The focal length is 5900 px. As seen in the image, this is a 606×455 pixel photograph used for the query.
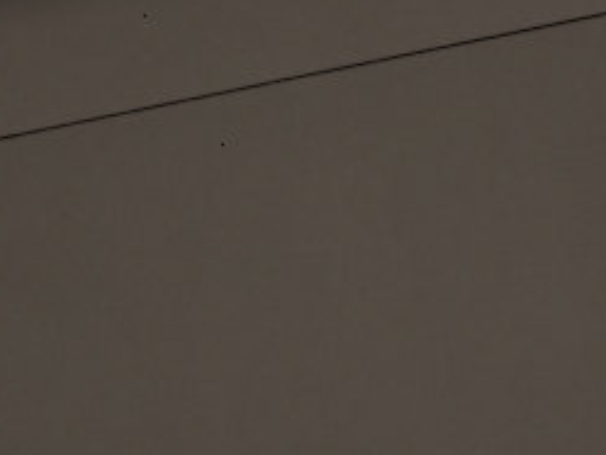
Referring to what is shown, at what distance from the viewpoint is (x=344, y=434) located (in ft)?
4.469

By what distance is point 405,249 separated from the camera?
54.53 inches

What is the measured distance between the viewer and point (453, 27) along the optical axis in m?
1.413

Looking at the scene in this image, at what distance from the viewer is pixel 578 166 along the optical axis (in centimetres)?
139.9

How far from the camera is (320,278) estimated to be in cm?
137.9

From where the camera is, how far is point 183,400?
136.2cm

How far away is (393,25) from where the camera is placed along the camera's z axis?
141.1cm

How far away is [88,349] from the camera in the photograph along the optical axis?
4.480ft
